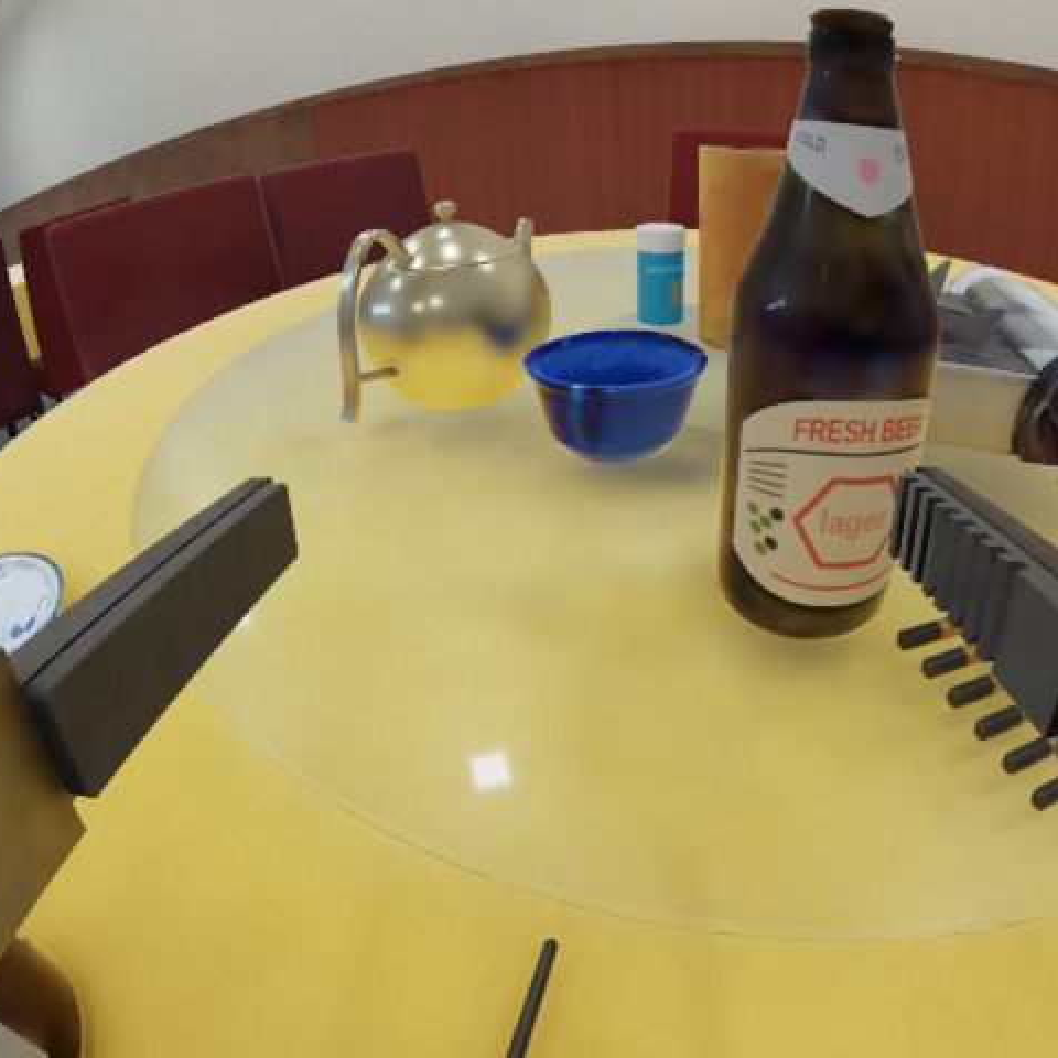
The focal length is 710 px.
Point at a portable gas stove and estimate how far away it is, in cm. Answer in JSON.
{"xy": [1026, 404], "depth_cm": 32.3}
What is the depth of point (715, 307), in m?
0.545
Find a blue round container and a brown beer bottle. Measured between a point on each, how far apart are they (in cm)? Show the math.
Blue round container: pixel (635, 419), depth ≈ 36.1 cm
Brown beer bottle: pixel (799, 325), depth ≈ 20.1 cm
Difference across the image ≈ 4.2 cm
Depth difference = 36.1 - 20.1 = 16.0 cm
Distance = √(difference across the image² + depth difference²) = √(4.2² + 16.0²) = 16.5 cm
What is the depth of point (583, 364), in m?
0.428
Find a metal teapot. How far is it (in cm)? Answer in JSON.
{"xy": [455, 353], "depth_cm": 41.2}
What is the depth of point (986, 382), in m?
0.323
